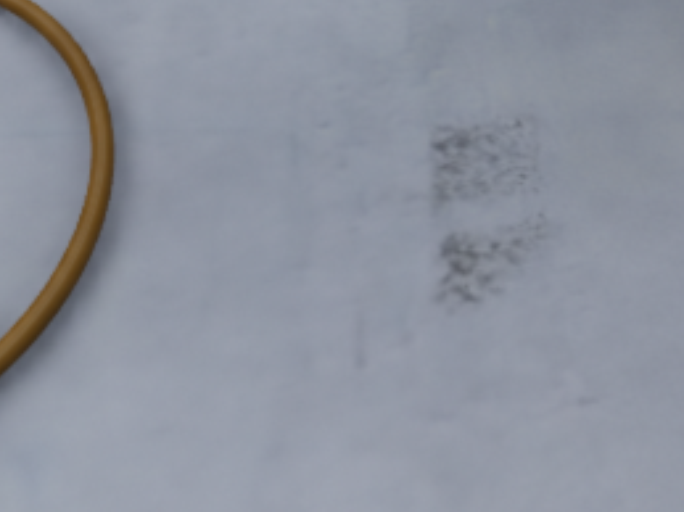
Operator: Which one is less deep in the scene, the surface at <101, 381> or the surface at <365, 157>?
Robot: The surface at <101, 381>.
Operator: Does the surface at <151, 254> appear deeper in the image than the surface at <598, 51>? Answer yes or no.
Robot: No.
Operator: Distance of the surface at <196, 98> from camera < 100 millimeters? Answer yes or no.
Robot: No.
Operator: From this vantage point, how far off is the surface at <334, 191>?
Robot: About 272 millimeters.
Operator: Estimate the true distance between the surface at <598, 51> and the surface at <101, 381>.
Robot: About 148 millimeters.
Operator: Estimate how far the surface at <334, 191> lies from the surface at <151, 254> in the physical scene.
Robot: About 45 millimeters.
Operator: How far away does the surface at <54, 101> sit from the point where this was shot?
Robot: About 287 millimeters.
